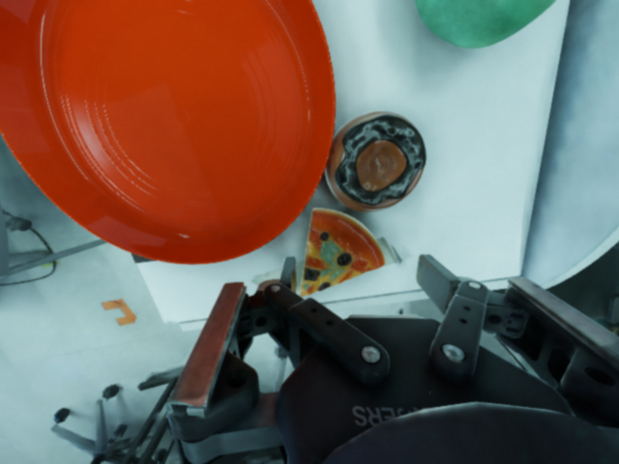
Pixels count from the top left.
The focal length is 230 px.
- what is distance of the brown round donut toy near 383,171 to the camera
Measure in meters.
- 0.134 meters
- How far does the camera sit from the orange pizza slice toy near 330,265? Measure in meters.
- 0.159 meters
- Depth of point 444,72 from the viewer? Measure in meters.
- 0.134 meters
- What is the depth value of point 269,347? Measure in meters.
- 1.263 meters
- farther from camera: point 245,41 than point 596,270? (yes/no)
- no
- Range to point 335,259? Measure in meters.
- 0.157 meters
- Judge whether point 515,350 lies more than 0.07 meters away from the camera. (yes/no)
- yes
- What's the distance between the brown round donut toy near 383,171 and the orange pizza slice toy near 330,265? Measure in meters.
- 0.071 meters
